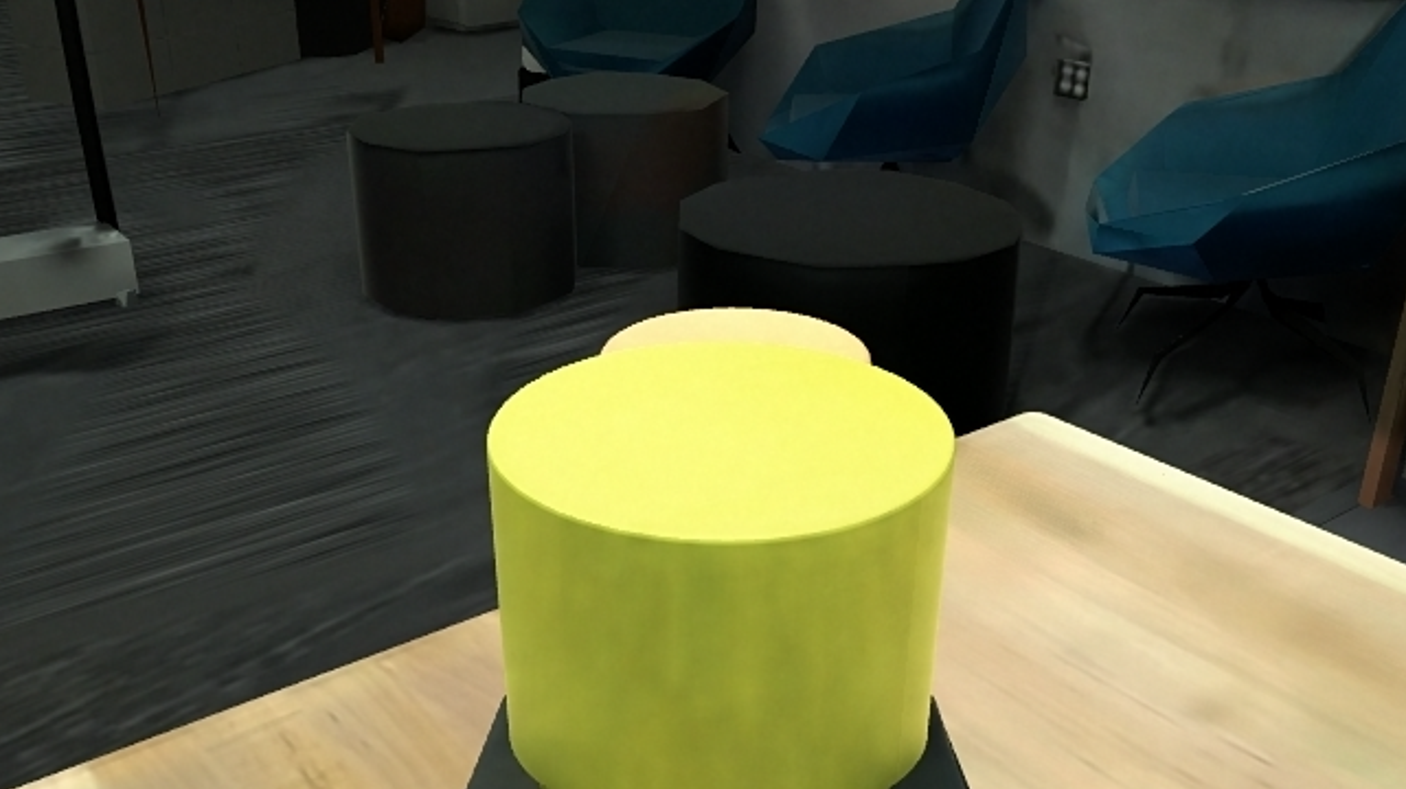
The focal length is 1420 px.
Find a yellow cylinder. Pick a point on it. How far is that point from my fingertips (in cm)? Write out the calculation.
Where the fingertips would meet: at (721, 782), depth ~ 14.3 cm
Yellow cylinder: at (678, 509), depth ~ 10.3 cm
Ahead = object depth - fingertip depth = 10.3 - 14.3 = -4.0 cm
Right of the fingertips ~ -0.3 cm
Down from the fingertips ~ -2.8 cm
Straight-line distance = sqrt(ahead**2 + right**2 + down**2) = sqrt((-4.0)**2 + (-0.3)**2 + (-2.8)**2) = 4.9 cm
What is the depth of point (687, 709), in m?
0.106
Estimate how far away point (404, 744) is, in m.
0.367
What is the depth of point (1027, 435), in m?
0.536
